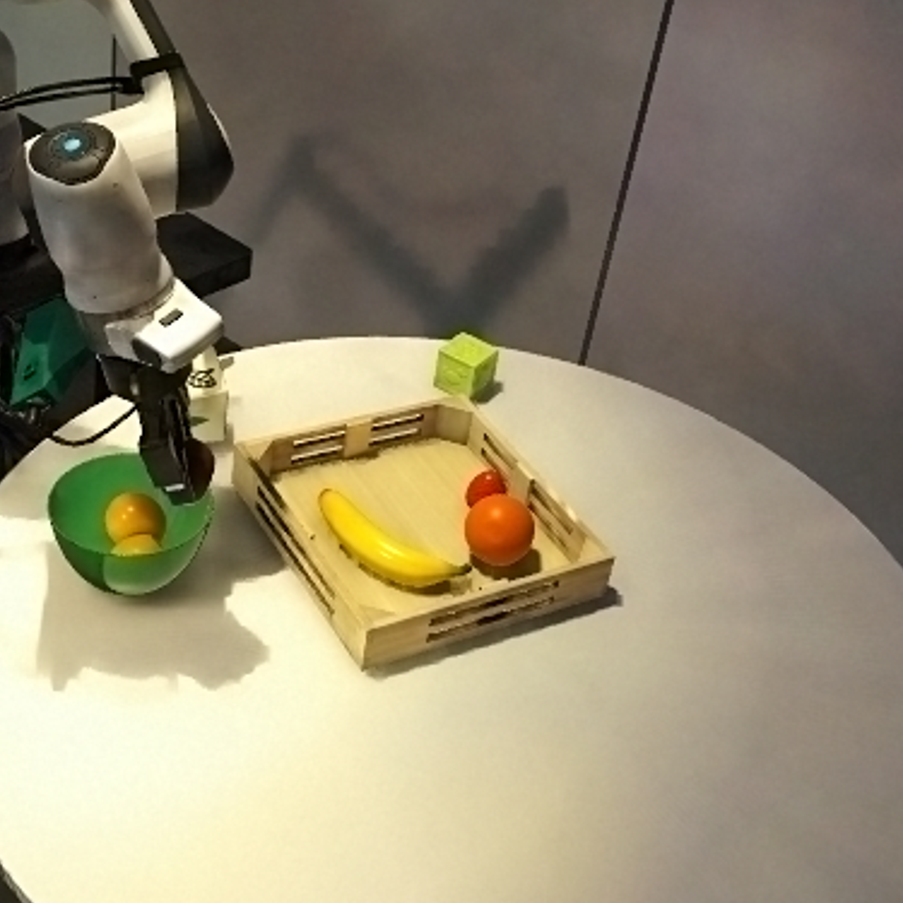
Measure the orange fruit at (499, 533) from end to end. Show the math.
Actual size ≈ 7.2 cm
Endpoints: (499, 494), (499, 565)
Size in the image = 565 - 494 = 71 px
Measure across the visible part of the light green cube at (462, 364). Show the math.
Actual size ≈ 7.0 cm
Endpoints: (438, 357), (493, 375)
Size in the image = √((493 - 438)² + (375 - 357)²) = 58 px
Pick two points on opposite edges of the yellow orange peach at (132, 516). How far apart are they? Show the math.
Actual size ≈ 5.7 cm
Endpoints: (105, 518), (166, 515)
Size in the image = √((166 - 105)² + (518 - 515)²) = 61 px
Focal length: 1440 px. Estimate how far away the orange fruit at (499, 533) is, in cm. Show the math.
Distance = focal length × actual size / size in the image = 1440 × 7.2 / 71 = 146.0 cm
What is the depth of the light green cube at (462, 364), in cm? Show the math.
Distance = focal length × actual size / size in the image = 1440 × 7.0 / 58 = 173.8 cm
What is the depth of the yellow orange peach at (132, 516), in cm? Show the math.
Distance = focal length × actual size / size in the image = 1440 × 5.7 / 61 = 134.6 cm
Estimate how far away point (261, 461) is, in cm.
149.2
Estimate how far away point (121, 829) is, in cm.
115.3
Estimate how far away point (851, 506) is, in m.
2.232
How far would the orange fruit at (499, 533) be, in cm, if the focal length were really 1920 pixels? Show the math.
Distance = focal length × actual size / size in the image = 1920 × 7.2 / 71 = 194.7 cm
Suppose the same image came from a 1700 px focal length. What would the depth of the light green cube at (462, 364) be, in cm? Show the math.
Distance = focal length × actual size / size in the image = 1700 × 7.0 / 58 = 205.2 cm
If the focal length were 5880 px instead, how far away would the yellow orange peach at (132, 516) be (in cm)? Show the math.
Distance = focal length × actual size / size in the image = 5880 × 5.7 / 61 = 549.4 cm
